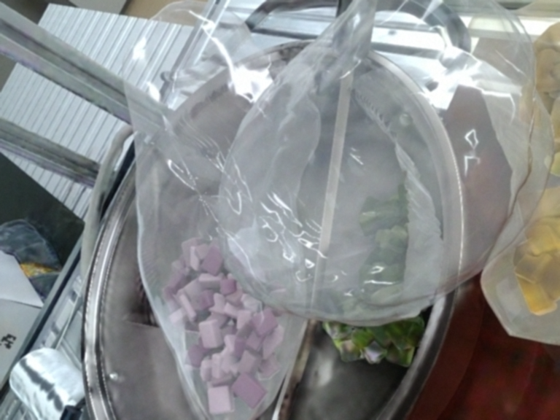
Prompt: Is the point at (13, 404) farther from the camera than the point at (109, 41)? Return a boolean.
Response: false

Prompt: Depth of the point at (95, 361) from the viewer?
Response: 0.354 meters

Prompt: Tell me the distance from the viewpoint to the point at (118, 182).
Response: 0.566 meters

